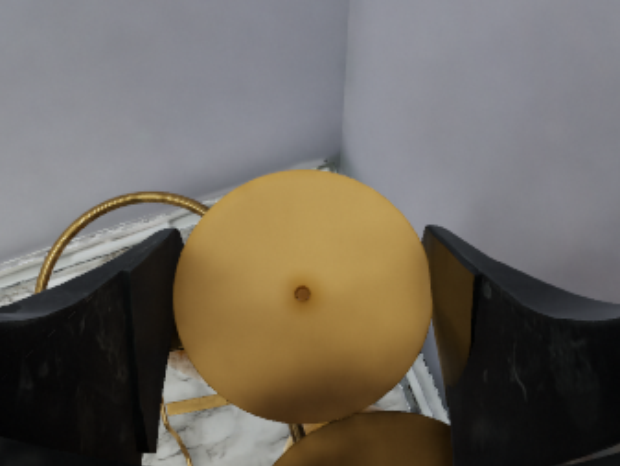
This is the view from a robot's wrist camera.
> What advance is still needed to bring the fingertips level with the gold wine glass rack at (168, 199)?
I'd say 2.0 cm.
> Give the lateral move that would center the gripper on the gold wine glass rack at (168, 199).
Roughly 4.8 cm left.
